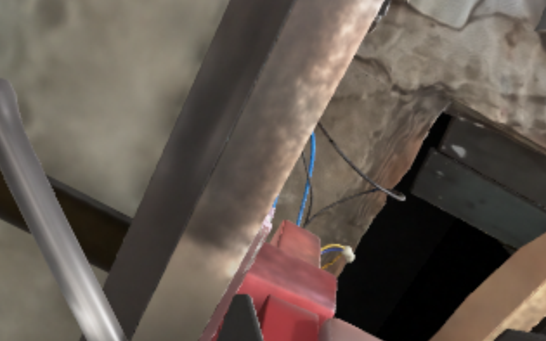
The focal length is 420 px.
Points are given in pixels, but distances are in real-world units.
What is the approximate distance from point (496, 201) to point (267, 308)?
493 mm

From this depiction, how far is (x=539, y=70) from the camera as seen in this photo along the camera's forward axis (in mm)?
493

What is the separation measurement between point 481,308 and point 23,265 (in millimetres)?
609

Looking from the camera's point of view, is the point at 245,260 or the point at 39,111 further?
the point at 39,111

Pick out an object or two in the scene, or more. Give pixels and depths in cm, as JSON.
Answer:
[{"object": "wooden board strip", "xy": [501, 296], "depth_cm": 28.9}]

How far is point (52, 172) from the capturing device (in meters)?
0.57

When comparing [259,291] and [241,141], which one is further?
[259,291]

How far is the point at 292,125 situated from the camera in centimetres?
20.1

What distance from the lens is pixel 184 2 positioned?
50.9 cm

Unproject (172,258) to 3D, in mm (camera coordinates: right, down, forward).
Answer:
(-54, 48, 222)

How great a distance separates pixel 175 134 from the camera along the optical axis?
0.21 metres

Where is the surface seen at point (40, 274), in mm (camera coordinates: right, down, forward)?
(-351, 157, 613)

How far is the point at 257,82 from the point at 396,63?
35.0 cm

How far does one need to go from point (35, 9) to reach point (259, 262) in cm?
47.8

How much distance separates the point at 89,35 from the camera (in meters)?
0.53

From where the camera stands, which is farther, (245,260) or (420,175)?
(420,175)

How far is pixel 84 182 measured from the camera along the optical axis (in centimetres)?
57.3

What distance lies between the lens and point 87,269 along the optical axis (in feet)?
0.31
